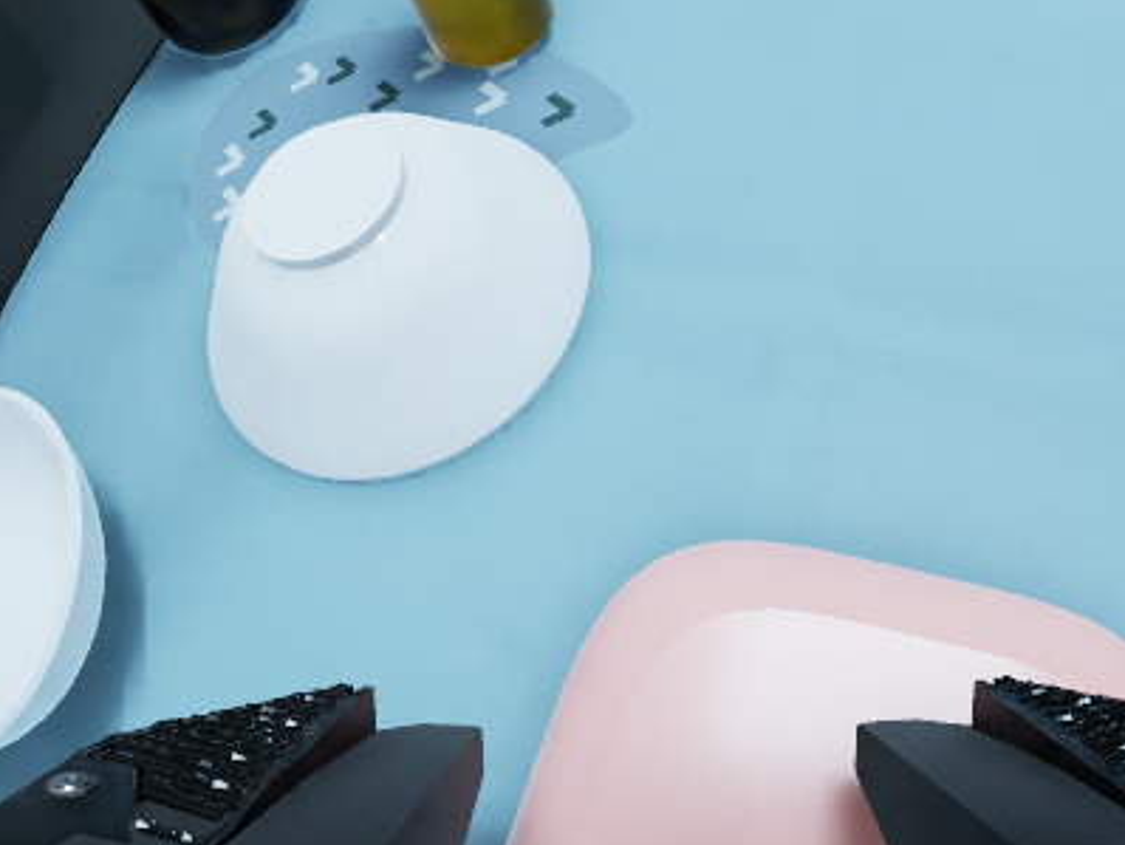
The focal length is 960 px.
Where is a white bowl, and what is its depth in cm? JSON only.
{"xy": [439, 238], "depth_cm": 21.1}
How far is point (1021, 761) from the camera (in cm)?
9.9
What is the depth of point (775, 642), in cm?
16.5
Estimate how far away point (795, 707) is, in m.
0.159
